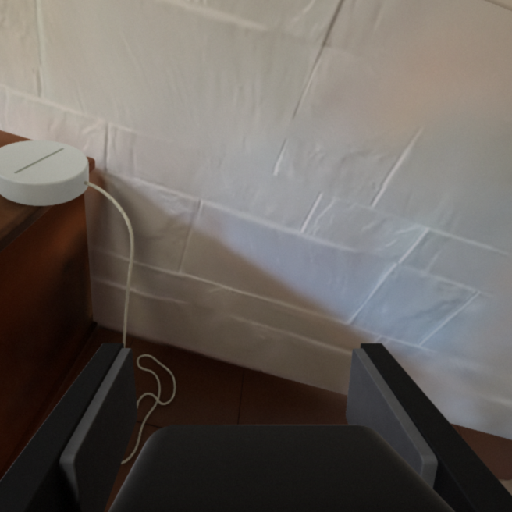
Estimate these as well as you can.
**Is point column 26, row 204 beyond where the jaws end up after a 20 inches advance along their pointing direction?**
no

**How far in the gripper's pointing direction does point column 86, row 161 lie beyond the fingertips? Measure in inches. Use a full sentence.**
The approach-axis offset between the TCP and point column 86, row 161 is 12.2 inches.

**Figure out the distance from the fingertips to point column 39, row 154. Measure in inches. Use a full sentence.**
The distance separating point column 39, row 154 from the fingertips is 15.4 inches.

**Please say if point column 26, row 204 is on the left or right of the tool. Use a full sentence.**
From the hand's current position, point column 26, row 204 is to the left.

**What direction, left or right, puts the gripper in line with point column 86, row 161? Use a full sentence.**
To reach point column 86, row 161, the hand has to go left.

